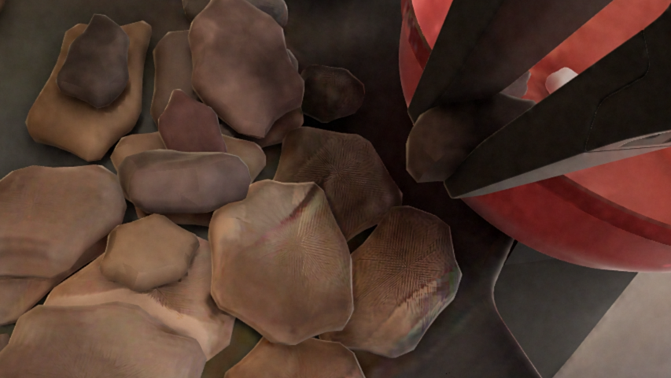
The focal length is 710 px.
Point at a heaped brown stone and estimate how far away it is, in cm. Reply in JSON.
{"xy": [78, 205], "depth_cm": 15.2}
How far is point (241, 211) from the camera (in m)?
0.163
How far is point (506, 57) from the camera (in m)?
0.133
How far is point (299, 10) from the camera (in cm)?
26.8
